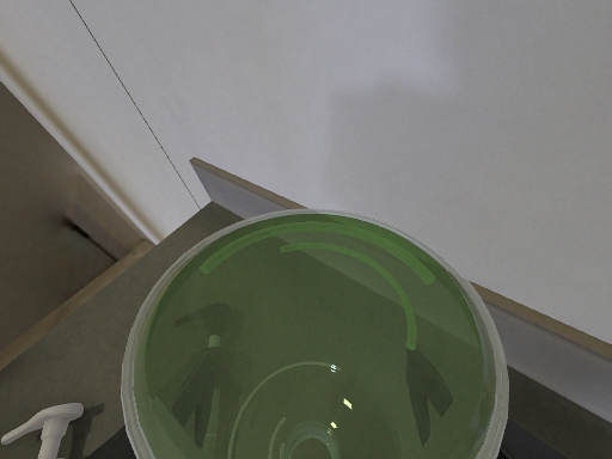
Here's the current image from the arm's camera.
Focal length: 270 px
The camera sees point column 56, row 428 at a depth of 165 mm.
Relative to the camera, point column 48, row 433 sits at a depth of 162 mm.
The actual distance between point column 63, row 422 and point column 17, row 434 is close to 28 mm.
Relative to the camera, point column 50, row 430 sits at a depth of 163 mm.
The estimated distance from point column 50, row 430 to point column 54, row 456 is 14 mm.
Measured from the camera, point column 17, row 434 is 167 mm away.
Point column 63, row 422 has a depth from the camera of 169 mm.
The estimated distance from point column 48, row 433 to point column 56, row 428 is 4 mm.
